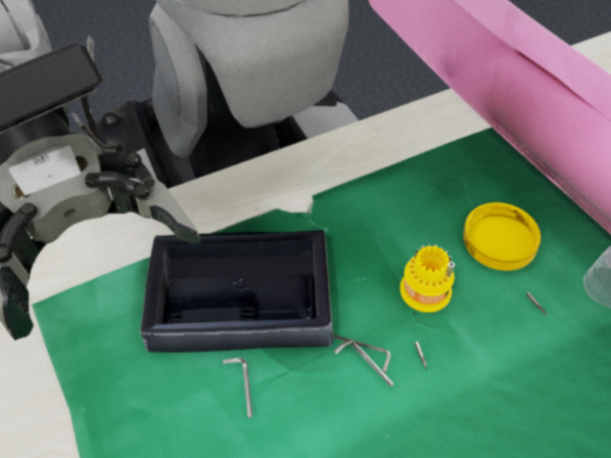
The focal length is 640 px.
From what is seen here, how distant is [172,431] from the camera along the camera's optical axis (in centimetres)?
58.3

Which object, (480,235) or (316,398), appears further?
(480,235)

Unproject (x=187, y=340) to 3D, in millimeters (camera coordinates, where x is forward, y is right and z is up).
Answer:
(612, -112, -105)

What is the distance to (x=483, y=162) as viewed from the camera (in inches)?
30.28

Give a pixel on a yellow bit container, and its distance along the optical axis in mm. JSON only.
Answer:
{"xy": [419, 287], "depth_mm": 627}

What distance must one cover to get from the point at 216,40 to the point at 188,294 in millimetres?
278

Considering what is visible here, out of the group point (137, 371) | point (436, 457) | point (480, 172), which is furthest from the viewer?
point (480, 172)

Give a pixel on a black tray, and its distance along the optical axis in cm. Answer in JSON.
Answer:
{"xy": [258, 282], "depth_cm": 67.3}

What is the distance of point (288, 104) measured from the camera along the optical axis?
2.688 ft

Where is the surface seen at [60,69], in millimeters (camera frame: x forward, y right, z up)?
(349, -135, 88)

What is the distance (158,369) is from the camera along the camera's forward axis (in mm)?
619

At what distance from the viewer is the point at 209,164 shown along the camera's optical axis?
121.6cm

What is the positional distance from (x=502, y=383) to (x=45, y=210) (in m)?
0.427

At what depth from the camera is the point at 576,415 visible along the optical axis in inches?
22.99

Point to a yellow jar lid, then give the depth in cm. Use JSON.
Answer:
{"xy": [501, 255], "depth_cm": 68.8}

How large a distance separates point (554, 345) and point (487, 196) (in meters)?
0.188

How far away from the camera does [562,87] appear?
0.689 meters

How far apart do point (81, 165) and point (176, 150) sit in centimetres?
73.2

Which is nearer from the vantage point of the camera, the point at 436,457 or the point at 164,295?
the point at 436,457

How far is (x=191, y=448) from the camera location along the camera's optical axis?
0.573 metres
